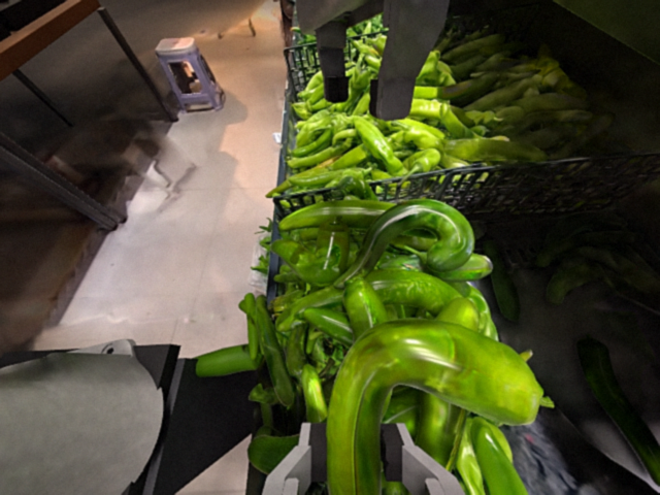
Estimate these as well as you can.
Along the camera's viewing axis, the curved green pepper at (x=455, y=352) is 11.2 centimetres out.
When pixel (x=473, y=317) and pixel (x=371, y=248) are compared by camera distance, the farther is pixel (x=371, y=248).
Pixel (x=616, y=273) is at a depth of 38.7 centimetres.
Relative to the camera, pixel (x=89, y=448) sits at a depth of 17.9 centimetres.
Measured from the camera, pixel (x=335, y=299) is 23.8 centimetres away.
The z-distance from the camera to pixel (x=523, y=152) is 34.3 centimetres.
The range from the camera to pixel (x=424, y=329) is 12.3 centimetres.
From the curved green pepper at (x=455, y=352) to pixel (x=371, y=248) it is 14.0 centimetres.
